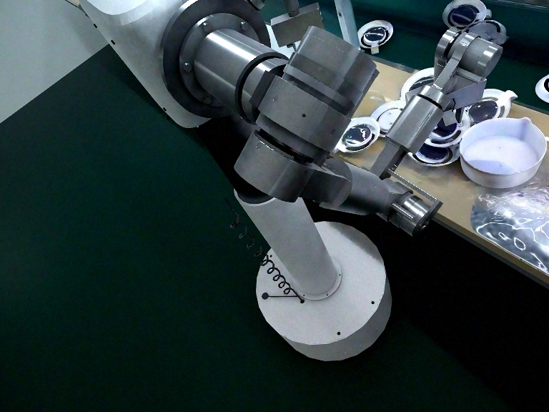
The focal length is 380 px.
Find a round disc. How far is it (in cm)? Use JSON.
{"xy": [374, 34], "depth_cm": 140.7}
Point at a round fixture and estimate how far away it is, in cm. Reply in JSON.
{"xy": [354, 136], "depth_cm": 113.1}
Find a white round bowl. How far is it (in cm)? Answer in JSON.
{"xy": [494, 145], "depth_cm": 98.0}
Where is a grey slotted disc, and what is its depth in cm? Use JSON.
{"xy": [486, 31], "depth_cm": 120.8}
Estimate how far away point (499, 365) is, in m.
1.35
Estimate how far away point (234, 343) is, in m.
1.74
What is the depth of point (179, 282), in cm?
205.0
